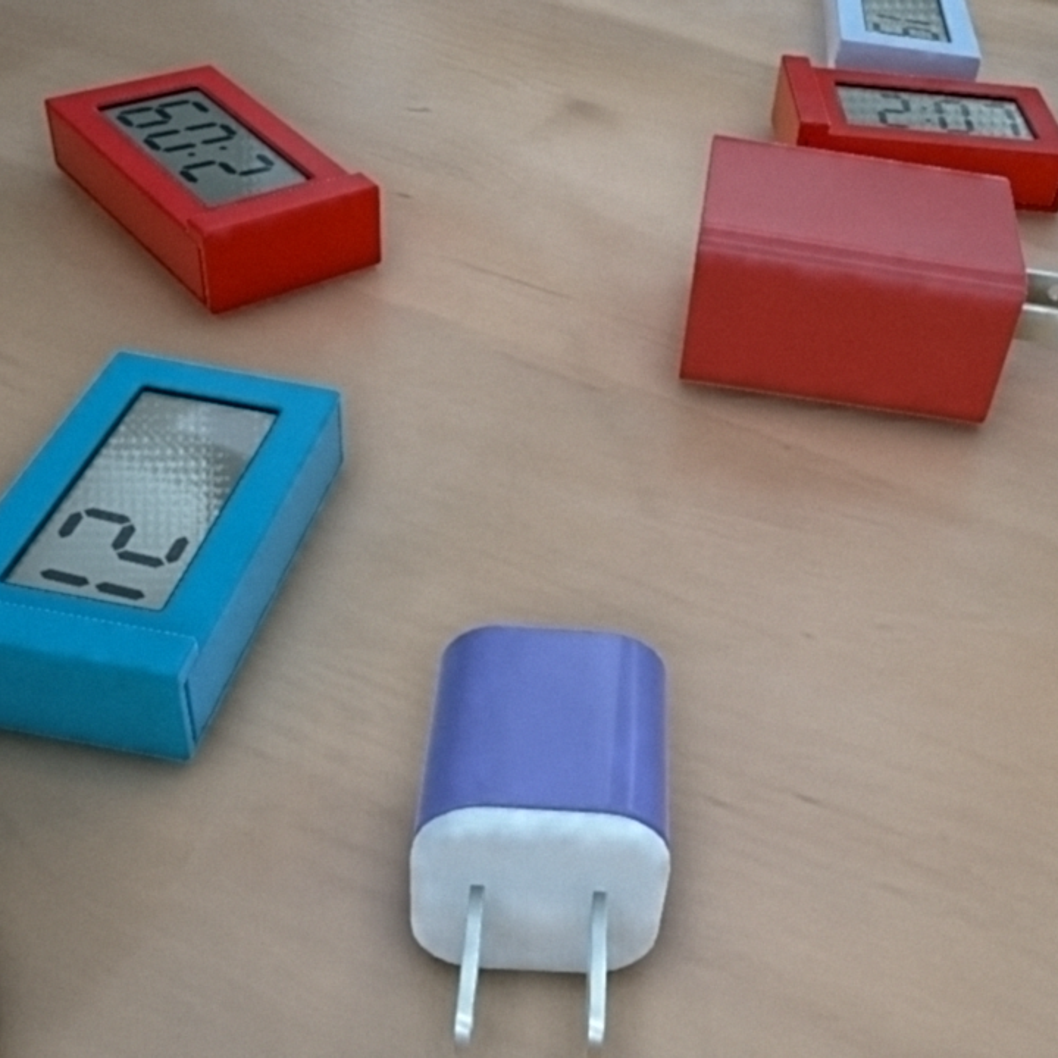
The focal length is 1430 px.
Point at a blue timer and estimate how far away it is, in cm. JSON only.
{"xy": [116, 656], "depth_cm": 16.4}
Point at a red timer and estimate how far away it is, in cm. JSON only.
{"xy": [256, 216], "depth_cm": 23.8}
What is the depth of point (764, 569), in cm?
21.4
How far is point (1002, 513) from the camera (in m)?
0.232
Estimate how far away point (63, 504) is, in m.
0.186
